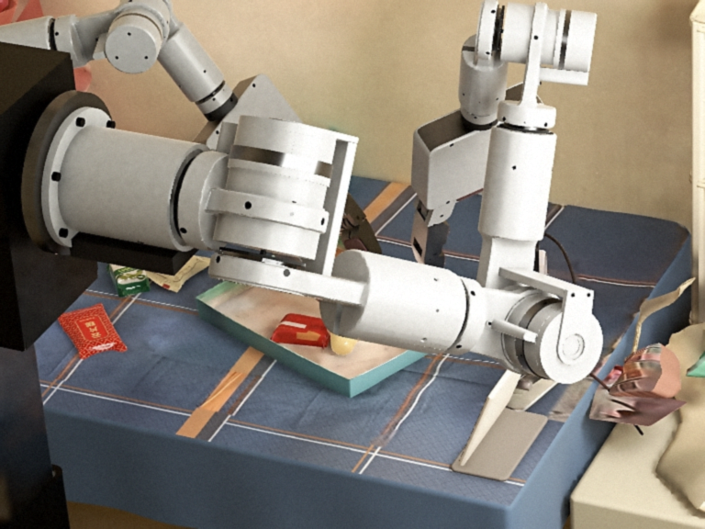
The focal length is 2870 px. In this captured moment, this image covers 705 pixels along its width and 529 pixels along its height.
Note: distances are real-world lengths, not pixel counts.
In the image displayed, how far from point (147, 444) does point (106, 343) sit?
0.204 metres

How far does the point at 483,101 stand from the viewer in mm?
3234

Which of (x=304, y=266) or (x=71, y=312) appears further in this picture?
(x=71, y=312)

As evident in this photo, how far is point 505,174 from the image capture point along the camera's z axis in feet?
10.340

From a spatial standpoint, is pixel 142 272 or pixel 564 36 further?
pixel 142 272

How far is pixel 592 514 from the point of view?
135.65 inches

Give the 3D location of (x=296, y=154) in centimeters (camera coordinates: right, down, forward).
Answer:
(-5.7, -11.1, 291.4)

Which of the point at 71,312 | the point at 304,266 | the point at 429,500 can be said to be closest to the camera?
the point at 304,266

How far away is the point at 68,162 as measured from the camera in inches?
117.86

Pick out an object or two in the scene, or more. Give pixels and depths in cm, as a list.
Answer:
- red patterned snack pack (94, 327): 369.3 cm

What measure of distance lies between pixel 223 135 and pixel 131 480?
0.708m

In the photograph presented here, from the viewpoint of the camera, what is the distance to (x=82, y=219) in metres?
3.005

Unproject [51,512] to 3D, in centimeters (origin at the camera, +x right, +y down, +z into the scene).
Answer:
(-35.2, 29.1, 336.3)

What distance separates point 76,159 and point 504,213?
487mm

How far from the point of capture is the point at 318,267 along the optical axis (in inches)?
117.52

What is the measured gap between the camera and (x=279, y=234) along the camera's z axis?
291.0 cm

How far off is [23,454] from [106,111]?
0.448 m

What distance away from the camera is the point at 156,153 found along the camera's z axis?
2969 millimetres
